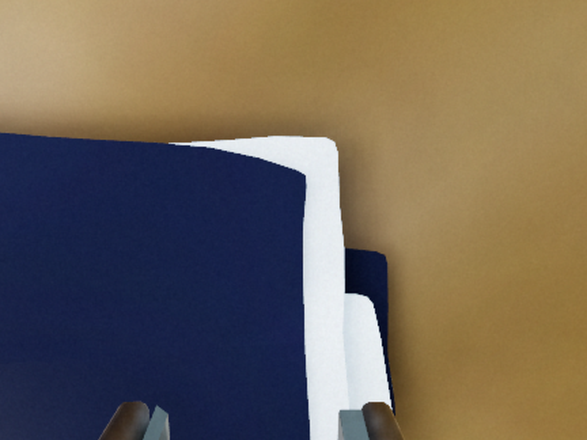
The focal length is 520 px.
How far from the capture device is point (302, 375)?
11.3 cm

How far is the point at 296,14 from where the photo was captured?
0.351ft

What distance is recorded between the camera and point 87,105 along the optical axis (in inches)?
4.66

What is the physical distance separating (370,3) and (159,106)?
0.05 metres

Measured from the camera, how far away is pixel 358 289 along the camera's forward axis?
115mm

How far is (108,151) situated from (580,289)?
10.5 cm

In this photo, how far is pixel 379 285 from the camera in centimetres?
11.4

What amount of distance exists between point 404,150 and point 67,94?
7.7cm

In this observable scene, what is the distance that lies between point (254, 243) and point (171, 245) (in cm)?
1.8

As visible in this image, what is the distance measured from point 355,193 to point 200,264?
37 mm

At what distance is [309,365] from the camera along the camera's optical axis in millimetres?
114

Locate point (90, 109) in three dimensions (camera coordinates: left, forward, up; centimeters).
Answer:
(4.7, 11.8, 2.5)

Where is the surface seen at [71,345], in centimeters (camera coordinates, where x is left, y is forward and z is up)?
(5.2, 11.9, -3.0)

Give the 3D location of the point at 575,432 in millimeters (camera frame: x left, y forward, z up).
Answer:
(-65, 120, -49)

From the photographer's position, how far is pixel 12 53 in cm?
11.8

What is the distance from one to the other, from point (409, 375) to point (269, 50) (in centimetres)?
8.0

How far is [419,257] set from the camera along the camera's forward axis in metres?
0.12

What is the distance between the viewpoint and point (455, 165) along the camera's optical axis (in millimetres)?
109
